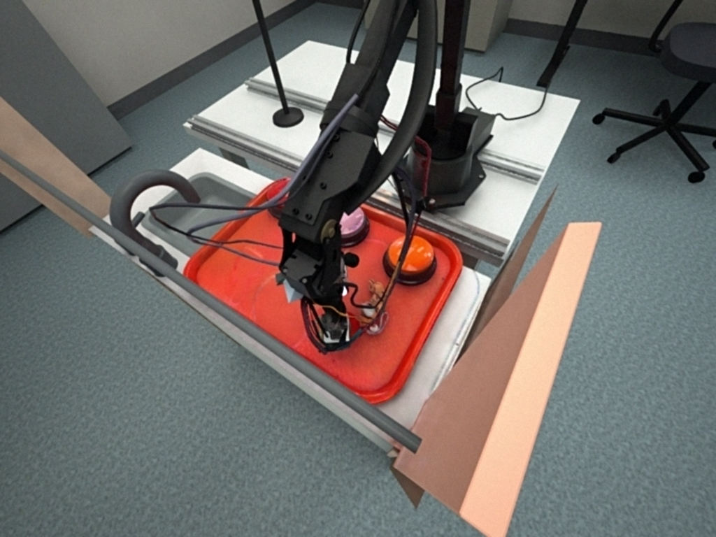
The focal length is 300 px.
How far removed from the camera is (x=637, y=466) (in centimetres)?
92.9

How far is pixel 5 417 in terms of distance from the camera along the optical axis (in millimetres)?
1140

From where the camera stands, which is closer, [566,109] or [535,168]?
[535,168]

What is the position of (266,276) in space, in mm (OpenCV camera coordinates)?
(-156, 14, 508)

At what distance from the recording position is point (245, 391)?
1.129 metres

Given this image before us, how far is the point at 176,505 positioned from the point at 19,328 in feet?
3.698

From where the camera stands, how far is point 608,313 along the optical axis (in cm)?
119.3

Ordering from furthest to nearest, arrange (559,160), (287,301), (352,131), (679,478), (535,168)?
(559,160) > (679,478) > (535,168) > (287,301) > (352,131)

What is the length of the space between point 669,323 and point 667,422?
388 millimetres

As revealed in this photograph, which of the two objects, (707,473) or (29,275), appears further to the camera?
(29,275)

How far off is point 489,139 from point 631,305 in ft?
3.681

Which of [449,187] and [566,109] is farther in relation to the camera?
[566,109]

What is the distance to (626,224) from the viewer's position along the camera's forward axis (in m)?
1.417

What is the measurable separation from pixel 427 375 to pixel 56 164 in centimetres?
71.0

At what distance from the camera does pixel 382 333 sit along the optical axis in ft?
1.443

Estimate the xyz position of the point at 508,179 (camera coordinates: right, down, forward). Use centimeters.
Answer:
(29.5, -17.5, 58.7)

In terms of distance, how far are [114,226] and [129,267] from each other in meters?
1.309

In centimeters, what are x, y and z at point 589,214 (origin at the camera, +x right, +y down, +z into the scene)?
(113.1, -26.4, 146.3)

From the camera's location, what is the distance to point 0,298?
1439 mm

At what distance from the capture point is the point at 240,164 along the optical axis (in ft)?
2.896

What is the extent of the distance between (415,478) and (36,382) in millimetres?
1743

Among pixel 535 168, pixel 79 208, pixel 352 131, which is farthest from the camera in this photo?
pixel 535 168

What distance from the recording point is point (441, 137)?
48.7 cm
